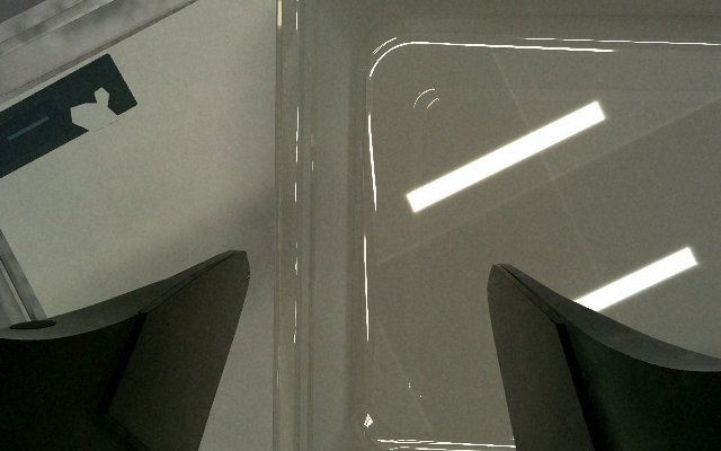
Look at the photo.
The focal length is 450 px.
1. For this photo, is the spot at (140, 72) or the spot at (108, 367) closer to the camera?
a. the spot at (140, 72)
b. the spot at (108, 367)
b.
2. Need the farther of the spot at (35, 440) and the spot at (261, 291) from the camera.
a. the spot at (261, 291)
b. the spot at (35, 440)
a.
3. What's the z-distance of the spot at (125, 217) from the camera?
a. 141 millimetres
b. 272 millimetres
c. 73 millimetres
b.
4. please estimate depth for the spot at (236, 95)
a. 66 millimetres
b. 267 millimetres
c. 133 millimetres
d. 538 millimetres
b.
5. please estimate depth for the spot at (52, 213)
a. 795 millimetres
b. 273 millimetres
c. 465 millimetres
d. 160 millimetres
b.
